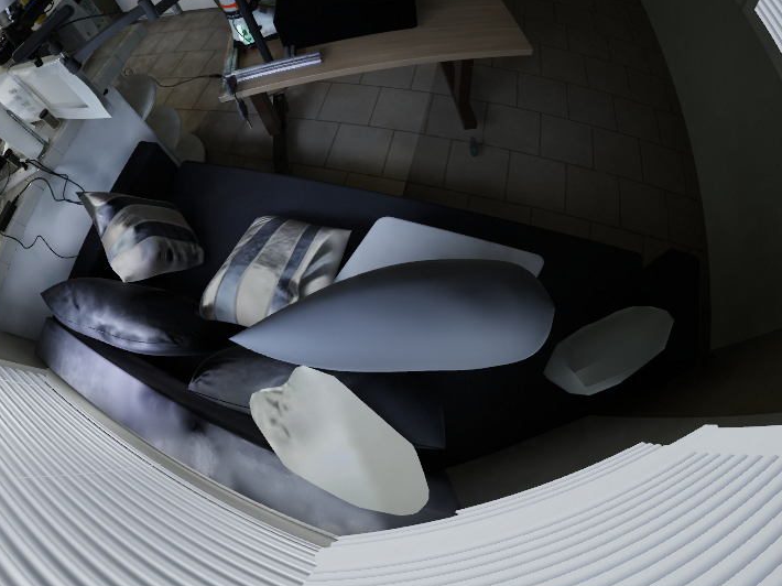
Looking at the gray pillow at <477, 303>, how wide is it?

18.0 cm.

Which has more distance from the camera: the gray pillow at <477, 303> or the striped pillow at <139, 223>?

The striped pillow.

